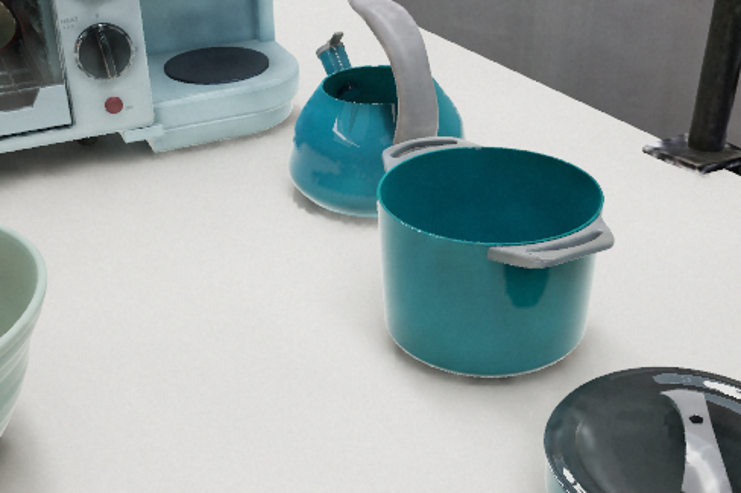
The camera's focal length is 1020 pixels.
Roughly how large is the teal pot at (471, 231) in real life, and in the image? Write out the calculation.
Physical span ≈ 10.6 cm
Edge pixels: (379, 243), (593, 278)
Apparent span = √((593 − 379)² + (278 − 243)²) = 217 px
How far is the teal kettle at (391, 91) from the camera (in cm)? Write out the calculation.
Physical span ≈ 12.8 cm
Edge pixels: (356, 215), (412, 18)
Apparent span = √((412 − 356)² + (215 − 18)²) = 205 px
Distance = focal length × physical span / apparent span = 1020 × 12.8 / 205 = 63.7 cm
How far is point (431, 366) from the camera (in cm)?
51.6
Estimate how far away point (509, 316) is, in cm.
48.4
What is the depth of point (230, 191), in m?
0.706
